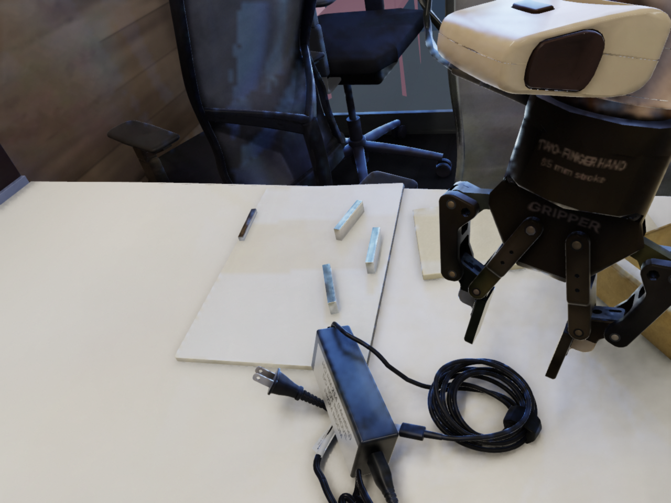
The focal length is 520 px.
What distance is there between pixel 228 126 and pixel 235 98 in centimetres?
6.5

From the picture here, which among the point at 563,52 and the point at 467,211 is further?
the point at 467,211

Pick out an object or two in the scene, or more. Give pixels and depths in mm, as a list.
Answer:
- chair (348, 47): 1630 mm
- black power adapter (352, 392): 381 mm
- metal bar (369, 261): 537 mm

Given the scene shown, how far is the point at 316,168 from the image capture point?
50.55 inches

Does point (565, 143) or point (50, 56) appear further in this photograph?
point (50, 56)

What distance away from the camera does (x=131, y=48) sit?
1505 mm

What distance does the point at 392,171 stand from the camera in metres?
2.139

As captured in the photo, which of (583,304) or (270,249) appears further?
(270,249)

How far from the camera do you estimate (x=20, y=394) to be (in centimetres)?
51.4

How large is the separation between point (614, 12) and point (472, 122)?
1.993 ft

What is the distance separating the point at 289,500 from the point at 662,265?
0.961ft

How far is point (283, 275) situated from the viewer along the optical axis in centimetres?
57.1

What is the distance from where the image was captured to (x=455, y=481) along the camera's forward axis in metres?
0.371

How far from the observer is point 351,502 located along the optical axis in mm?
360

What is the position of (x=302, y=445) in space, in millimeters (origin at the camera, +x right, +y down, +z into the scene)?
(-26, 155, 415)

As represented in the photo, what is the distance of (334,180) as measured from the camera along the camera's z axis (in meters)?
2.165

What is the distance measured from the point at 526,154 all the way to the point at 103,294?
20.49 inches

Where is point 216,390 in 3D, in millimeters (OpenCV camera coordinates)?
(-109, 127, 473)
